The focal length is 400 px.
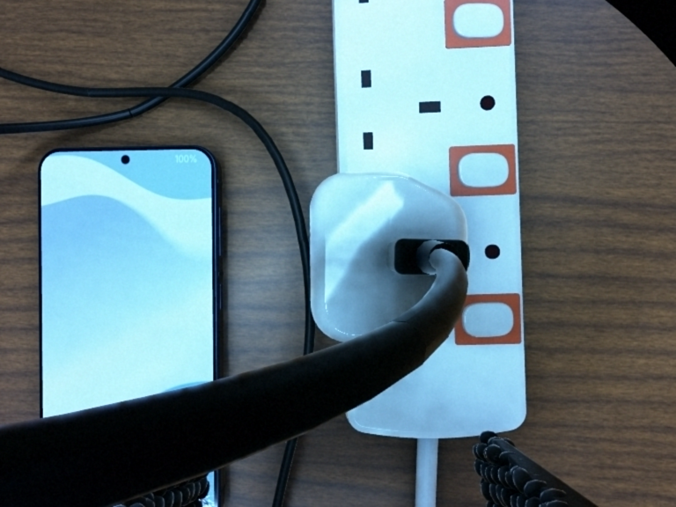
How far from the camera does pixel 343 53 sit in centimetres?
14.2

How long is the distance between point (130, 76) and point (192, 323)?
0.362 feet

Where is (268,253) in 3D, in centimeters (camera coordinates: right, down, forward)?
(-3.0, 0.0, 17.1)

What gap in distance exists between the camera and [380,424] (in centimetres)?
14.1

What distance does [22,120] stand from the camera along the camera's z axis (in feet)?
0.57

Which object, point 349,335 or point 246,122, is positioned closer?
point 349,335

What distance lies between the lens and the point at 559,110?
6.56 inches

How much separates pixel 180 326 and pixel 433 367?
0.10 meters

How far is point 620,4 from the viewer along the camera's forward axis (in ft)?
0.04

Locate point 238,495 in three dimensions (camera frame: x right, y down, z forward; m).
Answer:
(-0.043, 0.104, 0.171)

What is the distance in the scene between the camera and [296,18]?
0.17 meters

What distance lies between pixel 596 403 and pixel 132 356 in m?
0.19

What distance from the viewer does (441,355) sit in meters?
0.14

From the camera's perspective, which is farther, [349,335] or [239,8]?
[239,8]

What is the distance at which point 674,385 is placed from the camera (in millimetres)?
165

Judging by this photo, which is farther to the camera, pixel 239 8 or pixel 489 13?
pixel 239 8

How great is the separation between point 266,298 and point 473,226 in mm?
89
